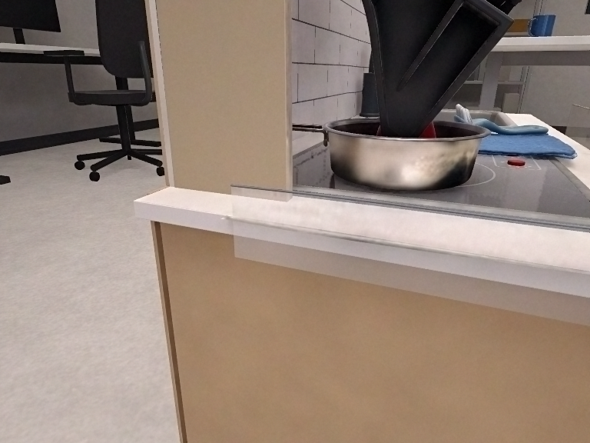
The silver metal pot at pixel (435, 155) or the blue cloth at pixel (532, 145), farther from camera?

The blue cloth is the farther one.

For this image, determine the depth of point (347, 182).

Approximately 9.2 inches.

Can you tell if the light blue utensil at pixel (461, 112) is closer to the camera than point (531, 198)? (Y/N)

N

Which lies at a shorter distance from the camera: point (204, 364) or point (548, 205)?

It looks like point (548, 205) is nearer.

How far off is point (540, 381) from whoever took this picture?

Around 6.9 inches.

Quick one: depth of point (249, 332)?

It's roughly 9.1 inches from the lens.

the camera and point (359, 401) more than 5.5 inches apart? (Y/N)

Y

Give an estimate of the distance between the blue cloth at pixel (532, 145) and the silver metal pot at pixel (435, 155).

About 7.0 inches apart.

